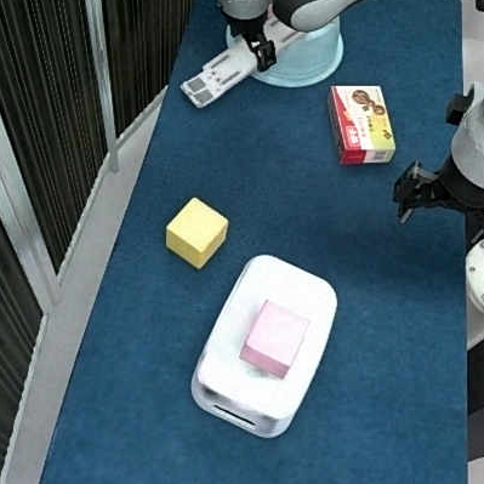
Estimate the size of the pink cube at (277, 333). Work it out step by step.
Physical size ≈ 9.4 cm
Endpoints: (260, 368), (289, 310)
Apparent size = sqrt((289 - 260)^2 + (368 - 310)^2) = 65 px
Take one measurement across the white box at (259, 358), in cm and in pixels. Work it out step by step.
Physical size ≈ 23.9 cm
Endpoints: (230, 421), (302, 270)
Apparent size = sqrt((302 - 230)^2 + (421 - 270)^2) = 167 px
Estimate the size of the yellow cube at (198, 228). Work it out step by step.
Physical size ≈ 9.5 cm
Endpoints: (179, 255), (212, 210)
Apparent size = sqrt((212 - 179)^2 + (255 - 210)^2) = 56 px
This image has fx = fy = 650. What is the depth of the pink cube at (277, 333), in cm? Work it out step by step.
Distance = focal length * physical size / apparent size = 650 * 9.4 / 65 = 94.0 cm
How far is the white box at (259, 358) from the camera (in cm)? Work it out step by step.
Distance = focal length * physical size / apparent size = 650 * 23.9 / 167 = 93.0 cm
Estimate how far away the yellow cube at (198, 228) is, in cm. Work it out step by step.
Distance = focal length * physical size / apparent size = 650 * 9.5 / 56 = 110.3 cm
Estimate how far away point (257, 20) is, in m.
1.072
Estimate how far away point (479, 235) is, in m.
0.808
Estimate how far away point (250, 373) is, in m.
0.898
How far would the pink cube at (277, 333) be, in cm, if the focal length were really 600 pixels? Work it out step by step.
Distance = focal length * physical size / apparent size = 600 * 9.4 / 65 = 86.8 cm
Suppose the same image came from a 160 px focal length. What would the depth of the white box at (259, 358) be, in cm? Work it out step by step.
Distance = focal length * physical size / apparent size = 160 * 23.9 / 167 = 22.9 cm
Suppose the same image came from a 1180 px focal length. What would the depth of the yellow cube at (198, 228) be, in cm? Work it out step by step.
Distance = focal length * physical size / apparent size = 1180 * 9.5 / 56 = 200.2 cm
